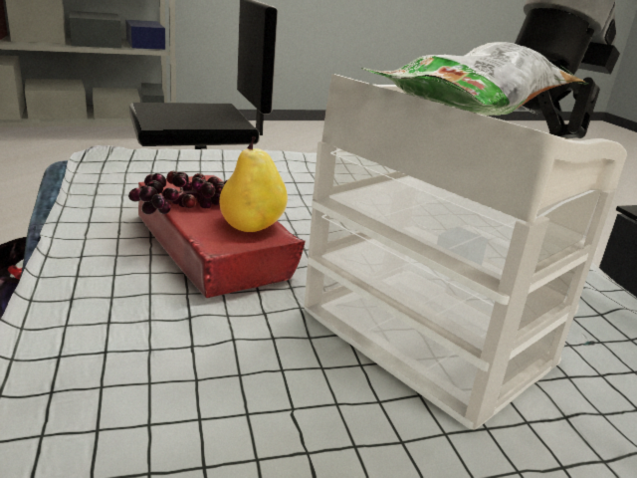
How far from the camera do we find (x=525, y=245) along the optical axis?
1.300ft

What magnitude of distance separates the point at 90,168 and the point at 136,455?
63.0 centimetres

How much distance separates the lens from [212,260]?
59.5 centimetres

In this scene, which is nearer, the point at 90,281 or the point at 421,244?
the point at 421,244

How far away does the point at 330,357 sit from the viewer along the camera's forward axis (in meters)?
0.54

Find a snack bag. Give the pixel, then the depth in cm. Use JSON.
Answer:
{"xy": [514, 83], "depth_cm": 45.1}

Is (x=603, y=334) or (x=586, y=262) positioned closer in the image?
(x=586, y=262)

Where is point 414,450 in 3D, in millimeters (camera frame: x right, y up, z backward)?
(75, -164, -446)

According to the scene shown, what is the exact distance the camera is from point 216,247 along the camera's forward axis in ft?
2.02

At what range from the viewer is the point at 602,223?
1.610 ft

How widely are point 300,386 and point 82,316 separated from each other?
0.23 metres

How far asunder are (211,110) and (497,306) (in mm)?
2083

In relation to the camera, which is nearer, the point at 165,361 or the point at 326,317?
the point at 165,361

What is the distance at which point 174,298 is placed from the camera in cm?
60.6

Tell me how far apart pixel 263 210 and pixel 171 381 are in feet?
0.72

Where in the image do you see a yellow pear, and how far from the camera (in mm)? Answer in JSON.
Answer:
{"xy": [243, 193], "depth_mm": 630}

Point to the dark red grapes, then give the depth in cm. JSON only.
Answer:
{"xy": [148, 192], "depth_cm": 65.5}

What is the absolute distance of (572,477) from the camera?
0.43 meters

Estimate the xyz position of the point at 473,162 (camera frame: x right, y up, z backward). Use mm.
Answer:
(112, 55, -415)

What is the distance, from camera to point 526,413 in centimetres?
49.3
